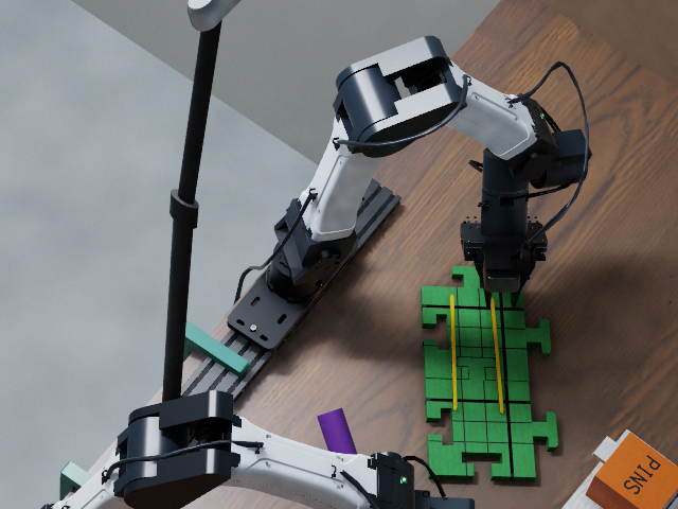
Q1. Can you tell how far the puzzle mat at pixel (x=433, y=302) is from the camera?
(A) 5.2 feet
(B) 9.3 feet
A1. (B) 9.3 feet

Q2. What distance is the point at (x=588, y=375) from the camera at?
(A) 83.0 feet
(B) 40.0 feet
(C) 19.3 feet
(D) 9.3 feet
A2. (D) 9.3 feet

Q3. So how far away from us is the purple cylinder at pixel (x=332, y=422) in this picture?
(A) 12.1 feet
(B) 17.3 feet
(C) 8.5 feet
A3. (C) 8.5 feet

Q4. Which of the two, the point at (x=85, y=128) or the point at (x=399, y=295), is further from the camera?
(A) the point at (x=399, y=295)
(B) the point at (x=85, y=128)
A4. (B) the point at (x=85, y=128)

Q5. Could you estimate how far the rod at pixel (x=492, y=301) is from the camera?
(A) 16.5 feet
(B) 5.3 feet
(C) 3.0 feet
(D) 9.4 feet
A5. (D) 9.4 feet

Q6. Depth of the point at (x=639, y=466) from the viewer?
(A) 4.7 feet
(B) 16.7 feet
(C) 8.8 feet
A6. (C) 8.8 feet

